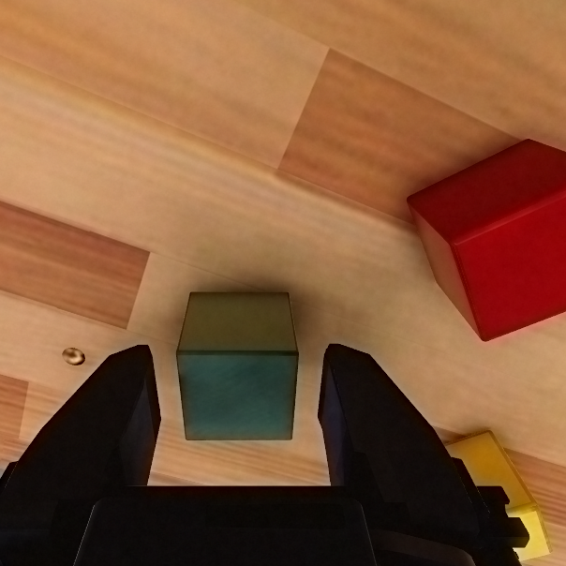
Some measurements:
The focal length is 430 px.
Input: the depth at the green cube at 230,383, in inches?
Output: Approximately 4.0 in.
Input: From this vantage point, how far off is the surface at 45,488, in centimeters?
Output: Approximately 6.6 cm.
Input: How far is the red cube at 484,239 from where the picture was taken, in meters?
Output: Approximately 0.088 m.
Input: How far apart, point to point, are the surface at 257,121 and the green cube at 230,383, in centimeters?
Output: Approximately 6.2 cm.
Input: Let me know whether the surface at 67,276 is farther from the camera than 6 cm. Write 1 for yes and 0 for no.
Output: 1
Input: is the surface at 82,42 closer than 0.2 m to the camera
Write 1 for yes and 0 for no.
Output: 1
